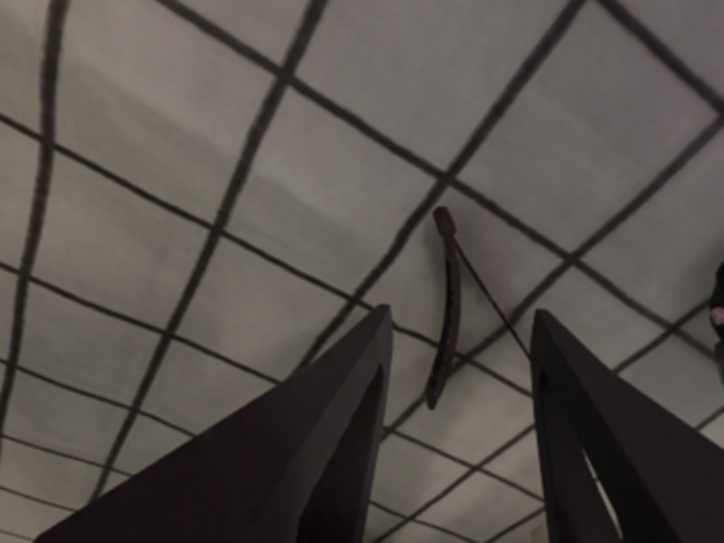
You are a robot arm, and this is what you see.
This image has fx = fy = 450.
(1) Please report the distance between the lens and the dark brown hair clip at <454, 299>.
Solution: About 0.111 meters
(2) The surface at <370, 459> is how far from the camera?
Solution: About 0.098 meters
(3) I want to know how far the surface at <303, 525> is from the camera.
Solution: About 0.092 meters
